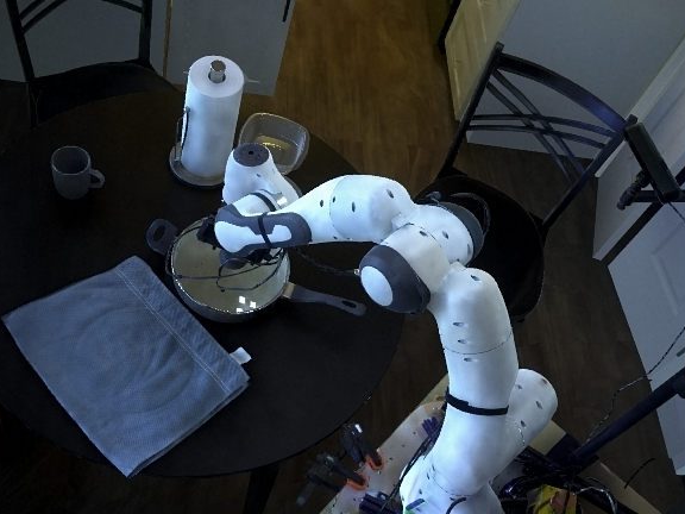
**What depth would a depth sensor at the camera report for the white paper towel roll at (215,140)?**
The depth is 1.97 meters.

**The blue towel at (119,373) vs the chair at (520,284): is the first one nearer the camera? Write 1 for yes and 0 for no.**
1

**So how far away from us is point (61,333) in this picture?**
Point (61,333) sits about 1.77 meters away.

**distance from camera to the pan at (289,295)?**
Approximately 1.89 meters.

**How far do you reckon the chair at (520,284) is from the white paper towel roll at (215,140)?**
It's about 1.04 meters.

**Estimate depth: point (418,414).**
Point (418,414) sits about 1.79 meters away.

